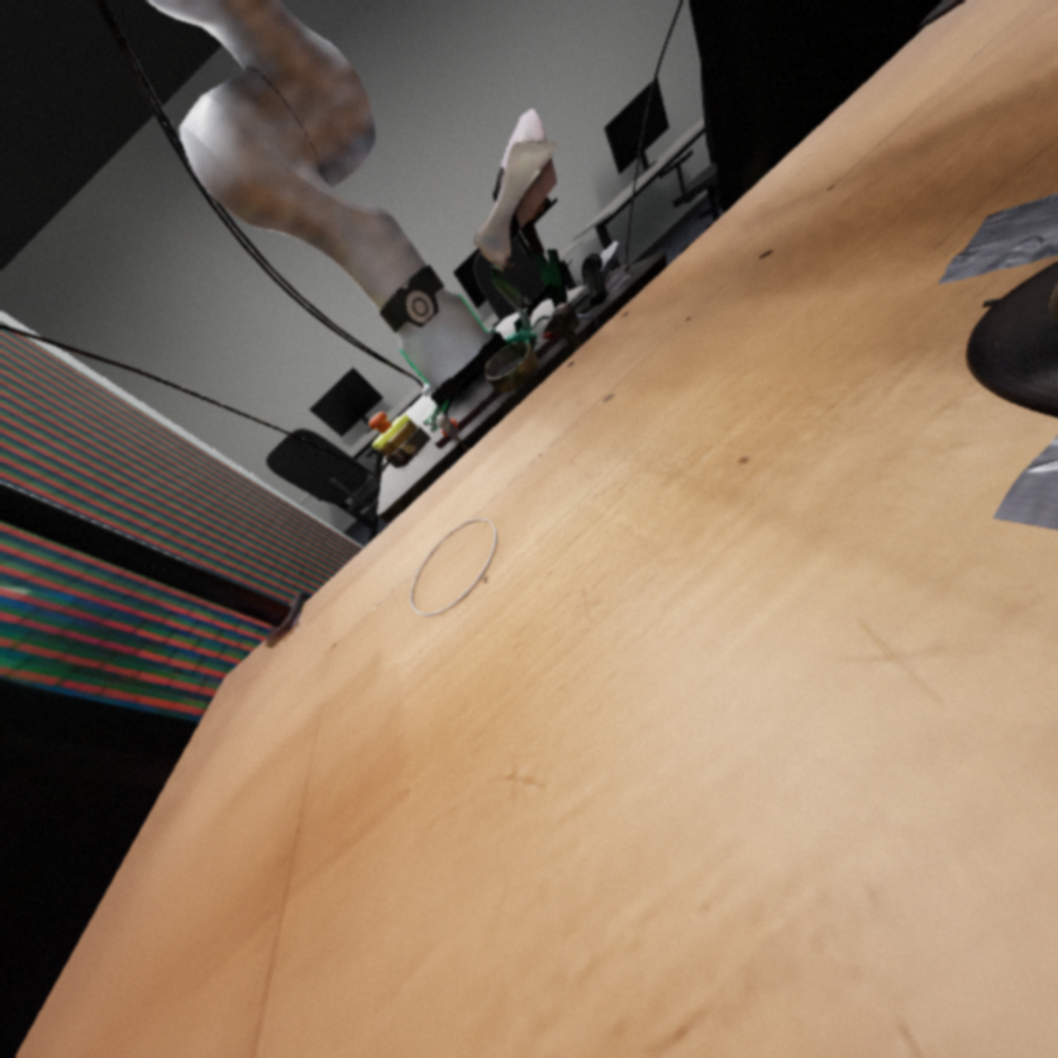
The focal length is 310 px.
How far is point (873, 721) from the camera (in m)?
0.07
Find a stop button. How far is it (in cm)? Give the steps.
Location: (410, 442)
Edge pixels: (378, 452), (411, 419)
Span in the image = sqrt((411 - 378)^2 + (452 - 419)^2) = 47 px
Physical span: about 8.9 cm
Distance = focal length * physical span / span in the image = 310 * 8.9 / 47 = 58.7 cm
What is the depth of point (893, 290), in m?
0.14
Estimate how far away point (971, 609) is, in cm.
7.1
